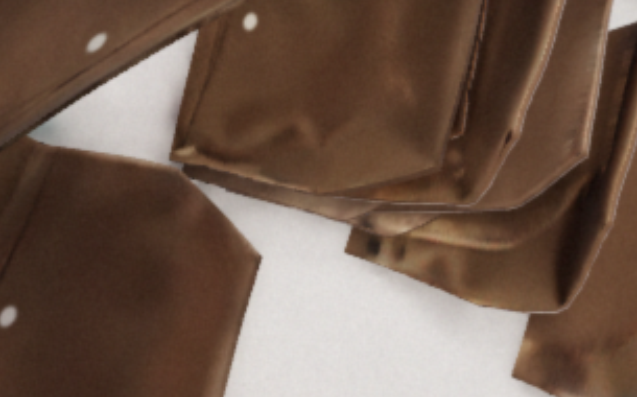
So how far away from us is the spot at pixel (447, 36) in this picture (centimeters)? Round it.
145 cm
How far away does the spot at pixel (95, 28) sit from the point where this was shot (centimeters)? Round it.
119 cm
Tell me the distance between the camera and the spot at pixel (195, 26). (in centimeters) Round it.
112 cm
Which one is closer up, the spot at pixel (581, 42) or the spot at pixel (34, 118)?
the spot at pixel (34, 118)
Quick sanity check: the spot at pixel (197, 24) more than 50 cm out from the camera?
yep
